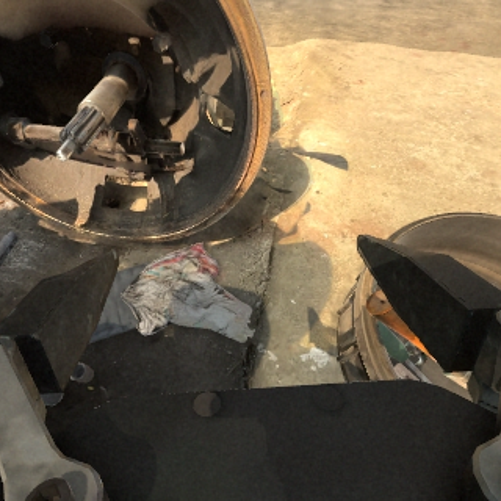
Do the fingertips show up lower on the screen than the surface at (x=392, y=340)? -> Nope.
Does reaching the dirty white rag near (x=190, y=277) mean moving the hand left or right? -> Easy: left.
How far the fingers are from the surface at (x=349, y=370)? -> I estimate 37.4 centimeters.
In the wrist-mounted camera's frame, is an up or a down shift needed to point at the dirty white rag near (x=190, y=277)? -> Down.
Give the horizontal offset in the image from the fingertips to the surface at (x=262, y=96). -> Roughly 5.1 centimeters to the right.
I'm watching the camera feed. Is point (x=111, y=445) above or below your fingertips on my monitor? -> In the image, point (x=111, y=445) is below the fingertips.
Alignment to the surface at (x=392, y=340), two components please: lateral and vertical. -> About 25.0 centimeters to the right and 26.3 centimeters down.
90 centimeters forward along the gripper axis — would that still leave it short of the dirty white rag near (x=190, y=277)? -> nope
